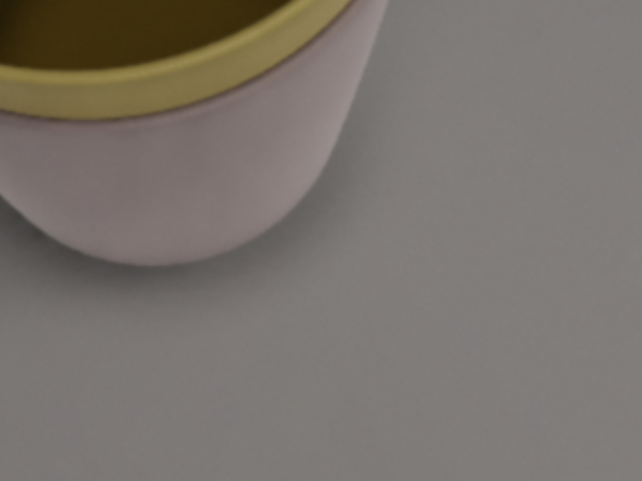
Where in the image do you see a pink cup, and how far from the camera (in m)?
(196, 177), 0.228 m

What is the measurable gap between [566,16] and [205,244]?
0.233 ft

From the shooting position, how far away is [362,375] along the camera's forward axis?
280 millimetres

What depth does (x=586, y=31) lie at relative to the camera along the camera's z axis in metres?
0.296

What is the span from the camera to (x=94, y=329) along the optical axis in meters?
0.282

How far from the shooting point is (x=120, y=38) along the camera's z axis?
279 mm

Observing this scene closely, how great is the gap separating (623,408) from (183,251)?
0.221 ft

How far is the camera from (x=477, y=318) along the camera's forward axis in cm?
28.2

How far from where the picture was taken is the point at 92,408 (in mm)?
278

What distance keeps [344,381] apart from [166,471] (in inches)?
1.14

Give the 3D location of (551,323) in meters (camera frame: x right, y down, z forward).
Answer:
(0.034, 0.012, 0.282)

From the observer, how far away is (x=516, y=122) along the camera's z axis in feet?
0.957

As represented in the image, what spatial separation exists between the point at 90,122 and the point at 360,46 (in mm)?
39

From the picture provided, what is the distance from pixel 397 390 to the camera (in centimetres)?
27.9

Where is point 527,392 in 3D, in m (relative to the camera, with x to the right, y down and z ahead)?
(0.030, 0.022, 0.279)
